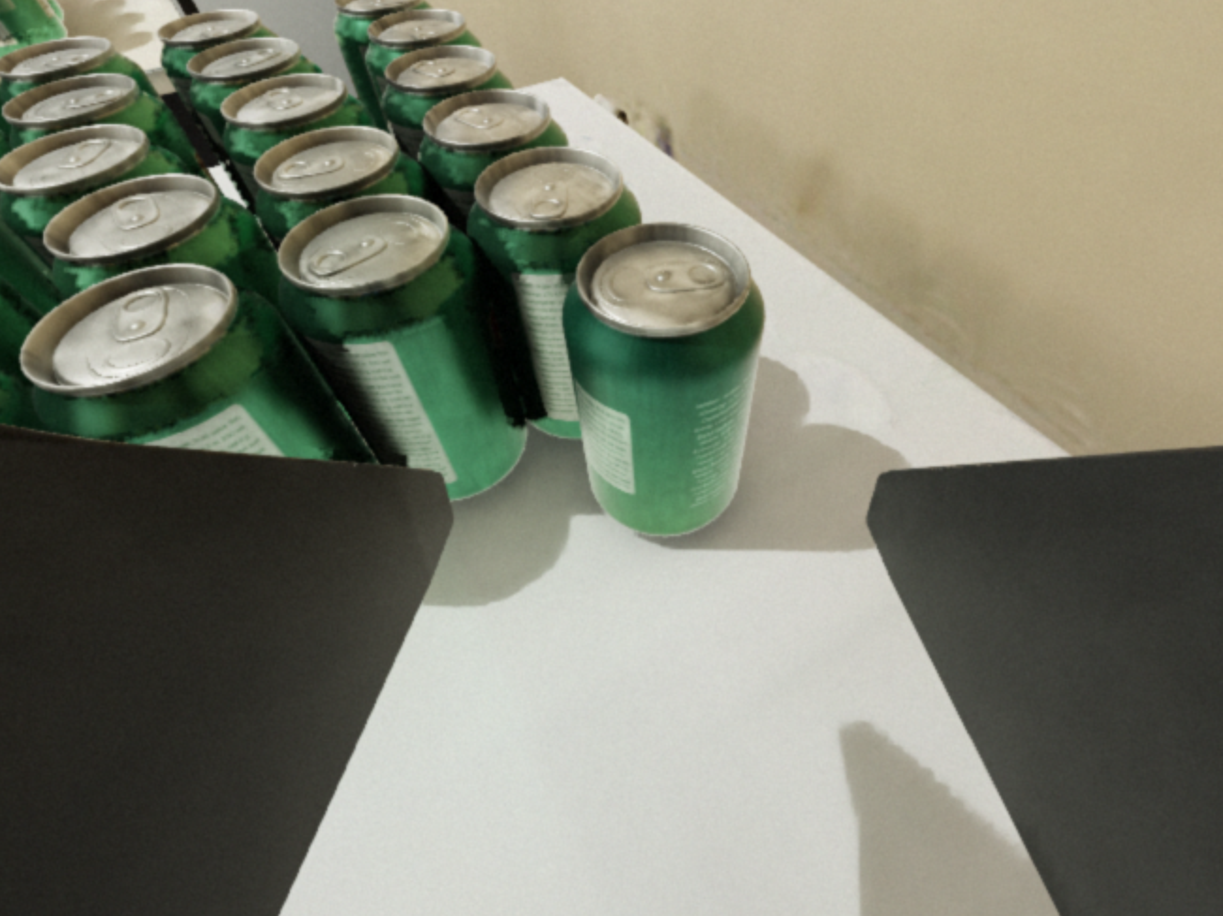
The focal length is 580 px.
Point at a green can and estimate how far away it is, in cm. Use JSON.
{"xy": [670, 311], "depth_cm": 17.2}
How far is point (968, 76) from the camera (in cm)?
30.4
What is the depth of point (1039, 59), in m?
0.272
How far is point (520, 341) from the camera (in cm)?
23.3
